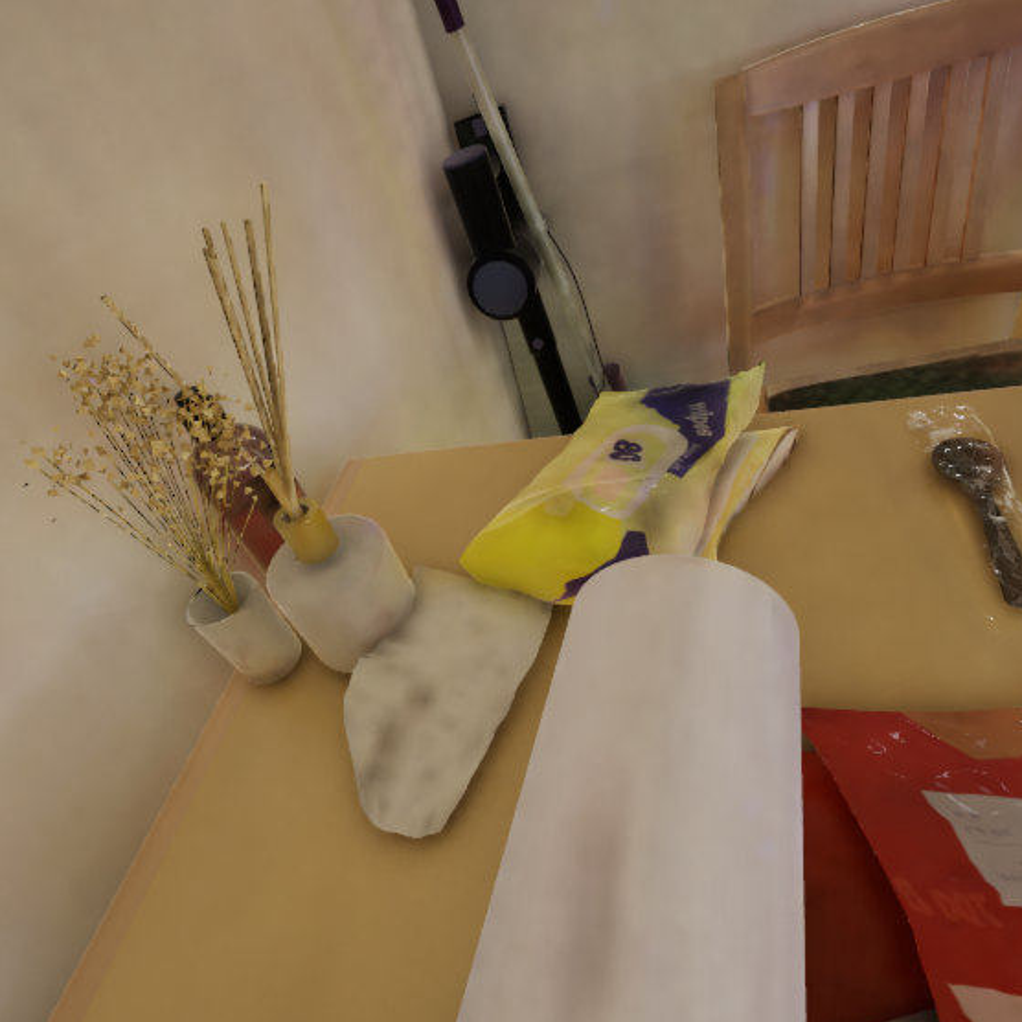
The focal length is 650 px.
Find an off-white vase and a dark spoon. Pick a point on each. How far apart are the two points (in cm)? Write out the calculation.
Off-white vase: pixel (317, 592), depth ~ 37.0 cm
Dark spoon: pixel (971, 454), depth ~ 40.7 cm
Gap across the image ~ 40.5 cm
Depth gap = 40.7 - 37.0 = 3.7 cm
Total distance = sqrt(gap across the image**2 + depth gap**2) = sqrt(40.5**2 + 3.7**2) = 40.7 cm
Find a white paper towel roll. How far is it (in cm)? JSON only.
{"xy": [657, 798], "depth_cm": 20.8}
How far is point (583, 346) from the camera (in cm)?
108.3
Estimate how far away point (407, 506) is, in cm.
53.2
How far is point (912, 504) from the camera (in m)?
0.41
